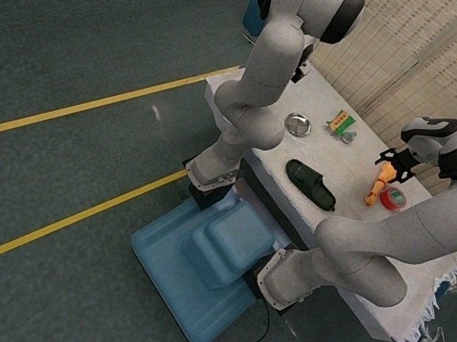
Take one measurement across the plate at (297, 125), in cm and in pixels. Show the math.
Actual size ≈ 13.9 cm
Endpoints: (288, 114), (308, 134)
Apparent size = sqrt((308 - 288)^2 + (134 - 114)^2) = 28 px
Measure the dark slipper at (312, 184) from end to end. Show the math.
Actual size ≈ 27.5 cm
Endpoints: (288, 161), (335, 205)
Apparent size = sqrt((335 - 288)^2 + (205 - 161)^2) = 64 px
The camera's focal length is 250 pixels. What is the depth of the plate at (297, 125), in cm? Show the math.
Distance = focal length * actual size / apparent size = 250 * 13.9 / 28 = 124.1 cm
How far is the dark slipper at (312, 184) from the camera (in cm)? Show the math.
Distance = focal length * actual size / apparent size = 250 * 27.5 / 64 = 107.4 cm
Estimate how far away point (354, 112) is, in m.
1.42
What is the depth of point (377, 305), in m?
0.63
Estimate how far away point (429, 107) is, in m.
1.26
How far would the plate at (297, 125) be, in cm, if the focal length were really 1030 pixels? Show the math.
Distance = focal length * actual size / apparent size = 1030 * 13.9 / 28 = 511.3 cm
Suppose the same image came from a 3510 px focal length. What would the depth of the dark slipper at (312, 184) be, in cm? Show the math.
Distance = focal length * actual size / apparent size = 3510 * 27.5 / 64 = 1508.2 cm
